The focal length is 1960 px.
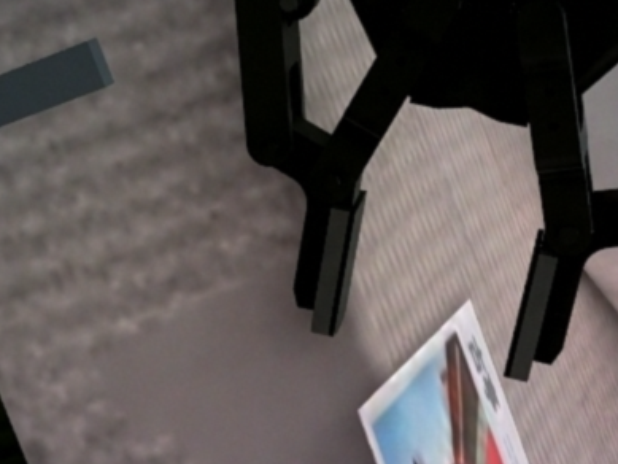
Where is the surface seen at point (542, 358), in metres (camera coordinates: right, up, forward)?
(0.063, -0.034, 0.528)

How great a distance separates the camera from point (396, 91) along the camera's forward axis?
0.504 m

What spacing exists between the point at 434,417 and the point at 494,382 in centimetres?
7.7

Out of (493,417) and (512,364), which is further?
(493,417)

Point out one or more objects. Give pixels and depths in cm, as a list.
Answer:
- postcard [437,429]: 58.6 cm

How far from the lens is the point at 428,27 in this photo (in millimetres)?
495

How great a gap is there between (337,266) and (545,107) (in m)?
0.072

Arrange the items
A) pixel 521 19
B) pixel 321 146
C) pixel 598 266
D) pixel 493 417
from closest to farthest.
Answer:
pixel 521 19
pixel 321 146
pixel 493 417
pixel 598 266

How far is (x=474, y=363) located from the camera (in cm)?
64.4

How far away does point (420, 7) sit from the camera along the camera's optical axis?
1.620 feet

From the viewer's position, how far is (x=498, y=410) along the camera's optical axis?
65.2 cm

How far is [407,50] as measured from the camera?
50.0cm

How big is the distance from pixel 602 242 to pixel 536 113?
0.042 m

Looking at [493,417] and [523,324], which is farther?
[493,417]

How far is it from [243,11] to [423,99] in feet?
0.170

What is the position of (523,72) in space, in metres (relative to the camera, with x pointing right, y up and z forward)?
(0.054, 0.040, 0.497)

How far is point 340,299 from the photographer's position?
0.531 meters

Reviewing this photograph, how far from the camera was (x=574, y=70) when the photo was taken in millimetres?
501
